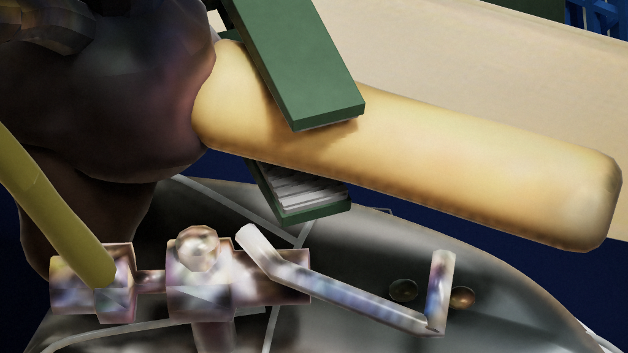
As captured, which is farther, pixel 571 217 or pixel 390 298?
pixel 390 298

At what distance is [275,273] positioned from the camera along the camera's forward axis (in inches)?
30.18

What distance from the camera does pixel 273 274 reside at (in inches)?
30.19

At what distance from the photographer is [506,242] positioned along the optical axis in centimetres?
91.6

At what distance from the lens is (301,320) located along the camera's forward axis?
2.658 ft

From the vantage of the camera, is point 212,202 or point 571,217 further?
point 212,202

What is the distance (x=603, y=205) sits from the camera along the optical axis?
74.4cm

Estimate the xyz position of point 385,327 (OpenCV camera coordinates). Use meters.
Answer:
(0.023, 0.049, 0.805)

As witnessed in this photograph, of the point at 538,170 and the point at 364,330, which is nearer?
the point at 538,170

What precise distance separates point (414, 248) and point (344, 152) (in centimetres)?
8.9

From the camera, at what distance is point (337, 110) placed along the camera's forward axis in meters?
0.740

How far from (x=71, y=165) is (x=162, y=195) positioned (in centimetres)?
8.3

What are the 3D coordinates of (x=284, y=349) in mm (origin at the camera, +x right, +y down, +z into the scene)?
(-10, 55, 803)

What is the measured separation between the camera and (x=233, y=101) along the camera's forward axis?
0.756 metres

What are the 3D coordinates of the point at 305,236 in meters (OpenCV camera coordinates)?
(-0.003, 0.020, 0.833)

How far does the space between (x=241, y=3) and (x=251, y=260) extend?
0.266 feet

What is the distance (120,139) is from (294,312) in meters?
0.090

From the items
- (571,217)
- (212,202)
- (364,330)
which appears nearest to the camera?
(571,217)

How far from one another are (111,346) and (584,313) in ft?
0.581

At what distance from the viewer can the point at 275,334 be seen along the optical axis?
0.807m

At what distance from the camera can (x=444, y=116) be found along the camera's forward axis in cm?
75.6

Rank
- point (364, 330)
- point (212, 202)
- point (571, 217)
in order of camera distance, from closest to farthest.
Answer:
point (571, 217)
point (364, 330)
point (212, 202)
